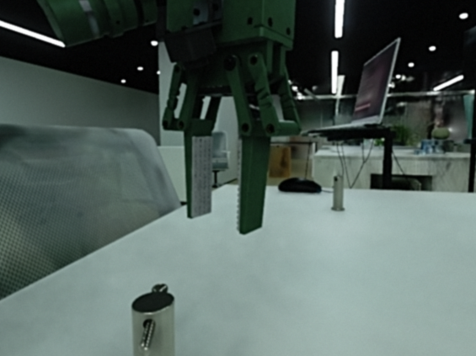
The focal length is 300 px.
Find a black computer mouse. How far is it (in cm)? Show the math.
Location: (296, 183)
Edge pixels: (278, 184), (319, 185)
Span in pixels = sqrt((319 - 278)**2 + (185 - 184)**2) = 41 px
True span ~ 10.4 cm
Distance = focal length * true span / span in pixels = 300 * 10.4 / 41 = 76.1 cm
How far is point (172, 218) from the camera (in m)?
0.536
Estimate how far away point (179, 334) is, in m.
0.221
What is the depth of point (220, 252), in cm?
37.9
